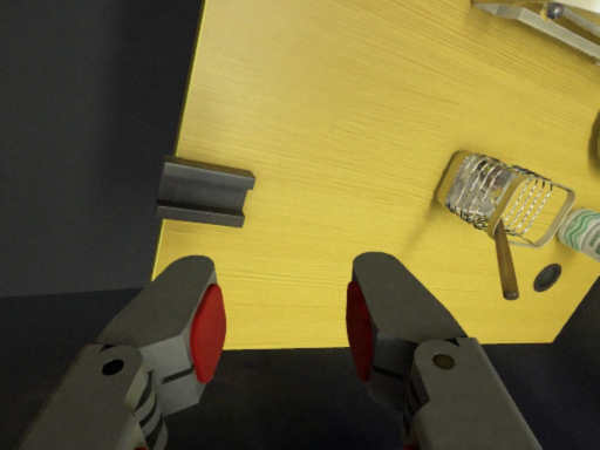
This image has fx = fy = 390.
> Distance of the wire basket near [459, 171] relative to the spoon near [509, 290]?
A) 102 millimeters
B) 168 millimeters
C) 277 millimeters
B
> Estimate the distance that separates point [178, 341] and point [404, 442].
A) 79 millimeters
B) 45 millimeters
A
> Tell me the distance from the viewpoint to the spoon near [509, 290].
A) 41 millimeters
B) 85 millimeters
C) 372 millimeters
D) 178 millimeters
C
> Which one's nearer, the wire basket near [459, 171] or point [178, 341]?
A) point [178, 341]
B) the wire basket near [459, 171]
A
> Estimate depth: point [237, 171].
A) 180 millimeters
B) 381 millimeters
B
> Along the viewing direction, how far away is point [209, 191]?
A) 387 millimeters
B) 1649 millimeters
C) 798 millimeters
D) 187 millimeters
A
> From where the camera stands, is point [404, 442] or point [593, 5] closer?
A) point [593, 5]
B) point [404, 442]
B
